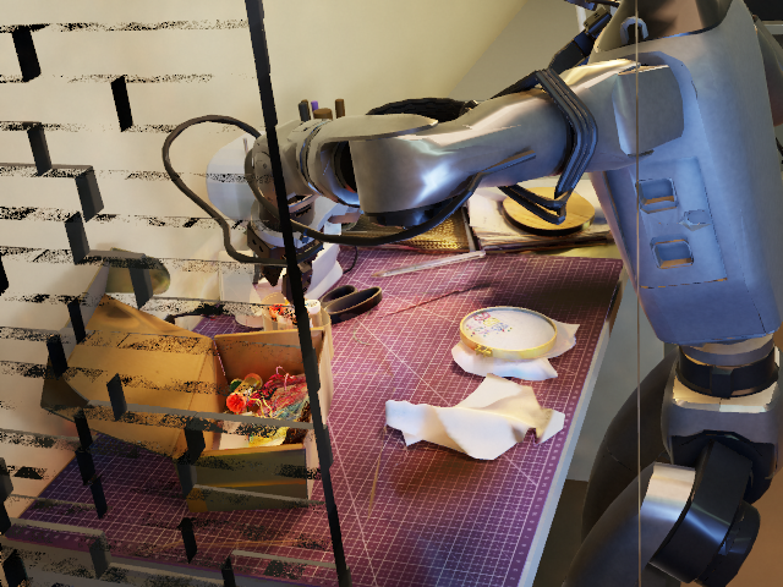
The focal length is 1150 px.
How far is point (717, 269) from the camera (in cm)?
96.3
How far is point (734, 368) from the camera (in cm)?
105.6
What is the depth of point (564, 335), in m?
1.20
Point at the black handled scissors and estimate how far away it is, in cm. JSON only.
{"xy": [332, 300], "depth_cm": 132.2}
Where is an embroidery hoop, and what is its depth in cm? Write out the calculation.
Location: (505, 328)
Opposite edges: (460, 338), (571, 347)
Size in pixels = sqrt((571 - 460)^2 + (347 - 338)^2) = 111 px
True size ≈ 11.3 cm
Distance from the camera = focal length * true size / size in pixels = 1150 * 11.3 / 111 = 117.1 cm
